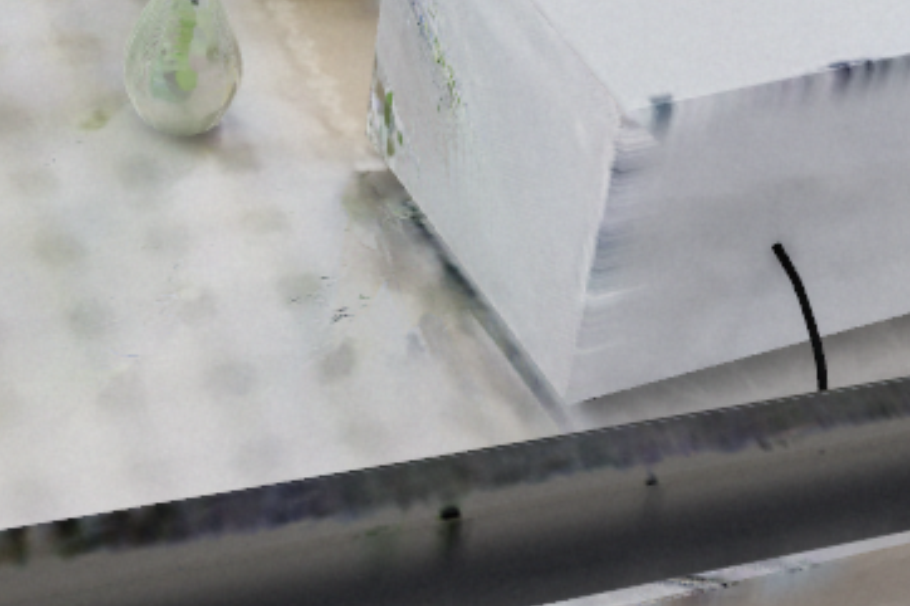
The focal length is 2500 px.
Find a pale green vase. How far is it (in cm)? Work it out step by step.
Location: (179, 46)
Edge pixels: (136, 21), (243, 67)
Size in the image = √((243 − 136)² + (67 − 21)²) = 116 px
True size ≈ 8.3 cm
Depth = focal length × true size / size in the image = 2500 × 8.3 / 116 = 178.9 cm
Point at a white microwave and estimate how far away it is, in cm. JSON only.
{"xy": [622, 167], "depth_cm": 153.5}
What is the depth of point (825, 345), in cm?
179.8
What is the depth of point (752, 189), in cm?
161.9
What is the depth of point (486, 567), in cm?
123.2
